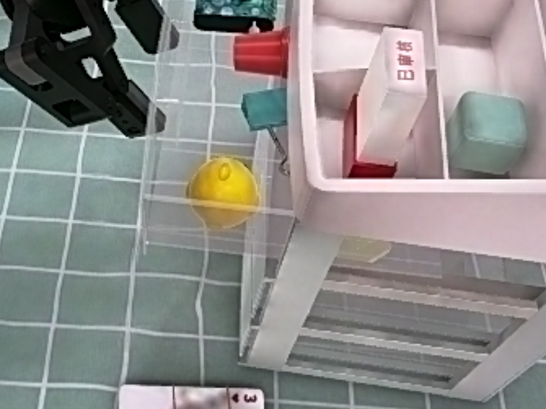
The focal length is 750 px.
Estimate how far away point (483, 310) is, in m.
0.356
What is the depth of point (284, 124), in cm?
40.2
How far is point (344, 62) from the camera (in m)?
0.359
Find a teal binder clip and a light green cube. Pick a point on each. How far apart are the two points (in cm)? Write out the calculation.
Teal binder clip: pixel (263, 116), depth ≈ 40.1 cm
Light green cube: pixel (499, 137), depth ≈ 30.5 cm
Difference in the image plane ≈ 8.5 cm
Depth difference = 40.1 - 30.5 = 9.6 cm
Total distance = sqrt(difference in the image plane^2 + depth difference^2) = sqrt(8.5^2 + 9.6^2) = 12.8 cm
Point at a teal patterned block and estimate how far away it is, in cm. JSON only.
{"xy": [240, 5], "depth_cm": 43.1}
